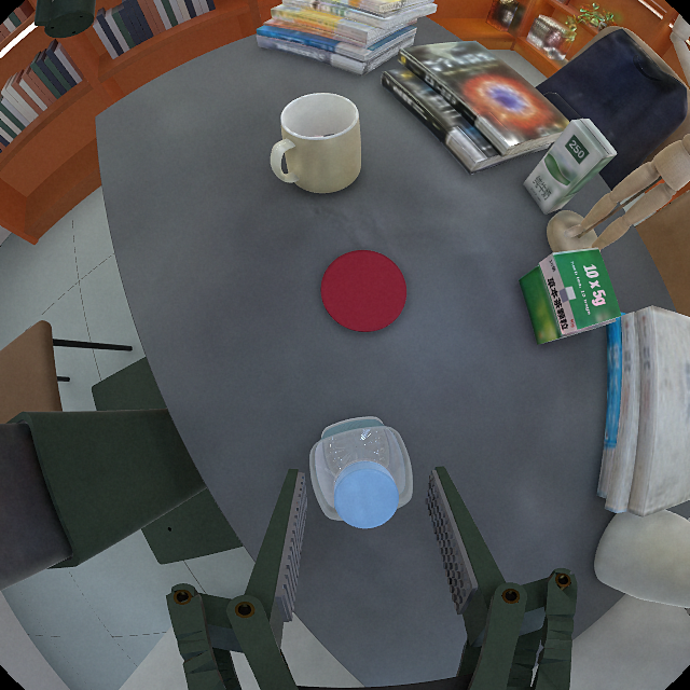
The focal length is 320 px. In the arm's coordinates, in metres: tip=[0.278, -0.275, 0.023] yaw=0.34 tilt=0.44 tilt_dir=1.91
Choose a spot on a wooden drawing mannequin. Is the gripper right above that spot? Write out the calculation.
Wooden drawing mannequin: at (559, 230)
Where the gripper would land: (357, 447)
Error right in the image ≈ 0.255 m
Error up in the image ≈ 0.235 m
Image right, in the arm's axes = (cos(yaw), sin(yaw)) = (cos(0.34), sin(0.34)) = (0.943, 0.333)
Image up, in the arm's axes = (-sin(yaw), cos(yaw)) = (-0.333, 0.943)
Move = error right × image right + error up × image up = 0.255 × (0.943, 0.333) + 0.235 × (-0.333, 0.943) = (0.162, 0.307) m
Goal = tip + move = (0.278, -0.275) + (0.162, 0.307) = (0.440, 0.032) m
Length of the move = √(0.162² + 0.307²) = 0.347 m
Lined up (within 0.02 m)? 0.347 ≥ 0.02, so no
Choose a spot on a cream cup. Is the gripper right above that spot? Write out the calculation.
Cream cup: at (313, 161)
Where the gripper would land: (357, 447)
Error right in the image ≈ -0.042 m
Error up in the image ≈ 0.274 m
Image right, in the arm's axes = (cos(yaw), sin(yaw)) = (cos(0.34), sin(0.34)) = (0.943, 0.333)
Image up, in the arm's axes = (-sin(yaw), cos(yaw)) = (-0.333, 0.943)
Move = error right × image right + error up × image up = -0.042 × (0.943, 0.333) + 0.274 × (-0.333, 0.943) = (-0.131, 0.244) m
Goal = tip + move = (0.278, -0.275) + (-0.131, 0.244) = (0.147, -0.031) m
Length of the move = √((-0.131)² + 0.244²) = 0.277 m
Lined up (within 0.02 m)? 0.277 ≥ 0.02, so no
